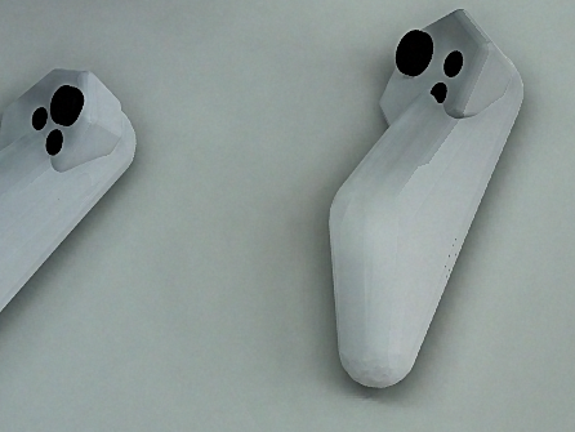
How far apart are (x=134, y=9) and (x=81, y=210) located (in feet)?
0.29

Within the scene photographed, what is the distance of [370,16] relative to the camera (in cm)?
109.1

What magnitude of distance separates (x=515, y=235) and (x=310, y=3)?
0.12 meters

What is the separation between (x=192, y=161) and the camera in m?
1.07

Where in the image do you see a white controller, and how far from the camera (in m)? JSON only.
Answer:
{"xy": [383, 289], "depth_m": 1.019}

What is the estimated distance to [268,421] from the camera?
103.7 cm

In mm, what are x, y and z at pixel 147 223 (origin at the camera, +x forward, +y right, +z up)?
(1065, -51, -3)

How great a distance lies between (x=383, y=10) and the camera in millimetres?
1091

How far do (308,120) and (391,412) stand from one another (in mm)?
117

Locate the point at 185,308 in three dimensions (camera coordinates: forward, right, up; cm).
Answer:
(105.3, -3.7, -3.4)

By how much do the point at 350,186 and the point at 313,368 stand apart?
0.07 metres

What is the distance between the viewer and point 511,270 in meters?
1.05

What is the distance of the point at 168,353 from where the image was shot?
1.05 m

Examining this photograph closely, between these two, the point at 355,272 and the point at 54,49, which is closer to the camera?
the point at 355,272

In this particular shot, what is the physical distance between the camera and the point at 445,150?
103.7 centimetres

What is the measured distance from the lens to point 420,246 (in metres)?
1.03
